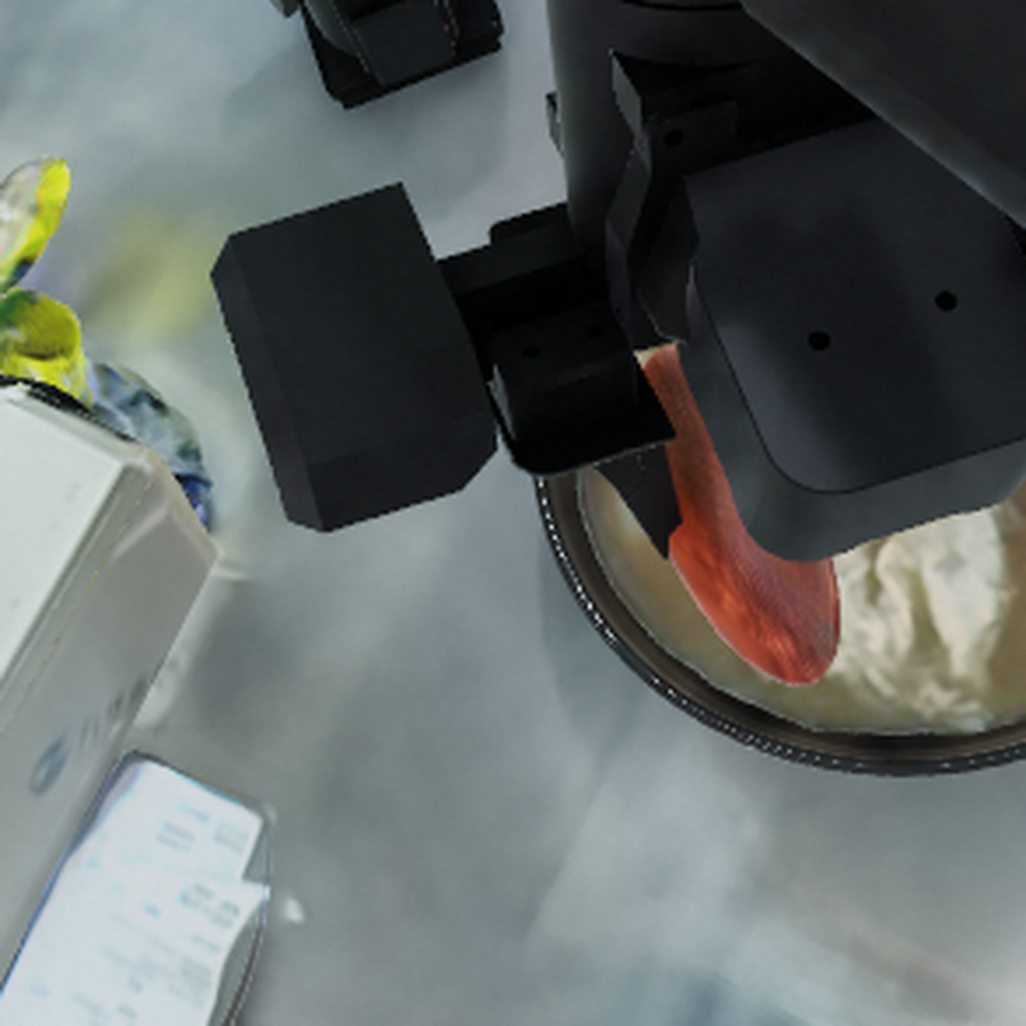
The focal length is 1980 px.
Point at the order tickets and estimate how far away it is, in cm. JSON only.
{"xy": [141, 915], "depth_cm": 61.5}
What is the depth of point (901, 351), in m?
0.293
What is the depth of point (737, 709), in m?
0.546
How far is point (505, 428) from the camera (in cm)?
36.2
